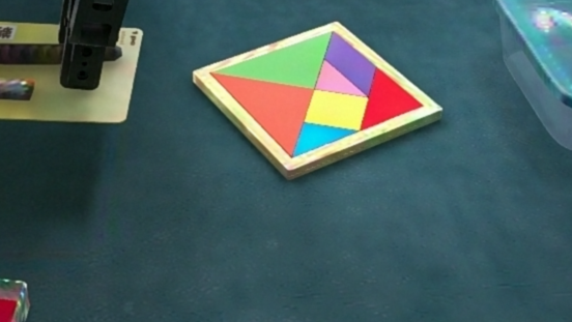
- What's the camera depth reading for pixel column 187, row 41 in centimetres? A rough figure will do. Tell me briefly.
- Looks like 86 cm.
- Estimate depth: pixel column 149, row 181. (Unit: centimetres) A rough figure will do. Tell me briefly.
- I'd say 74 cm.
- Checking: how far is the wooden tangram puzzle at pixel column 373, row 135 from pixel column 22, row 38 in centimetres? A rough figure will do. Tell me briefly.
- It's about 22 cm.
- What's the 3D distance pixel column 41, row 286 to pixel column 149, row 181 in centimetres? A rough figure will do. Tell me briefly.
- Roughly 10 cm in a straight line.
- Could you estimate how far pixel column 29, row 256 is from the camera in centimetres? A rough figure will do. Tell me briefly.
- That's 69 cm.
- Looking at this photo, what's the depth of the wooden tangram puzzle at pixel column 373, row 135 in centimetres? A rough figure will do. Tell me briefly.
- It's 77 cm away.
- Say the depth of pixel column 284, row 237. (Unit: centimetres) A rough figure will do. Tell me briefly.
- It's 71 cm away.
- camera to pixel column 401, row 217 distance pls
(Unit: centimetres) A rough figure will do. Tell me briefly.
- It's 72 cm away.
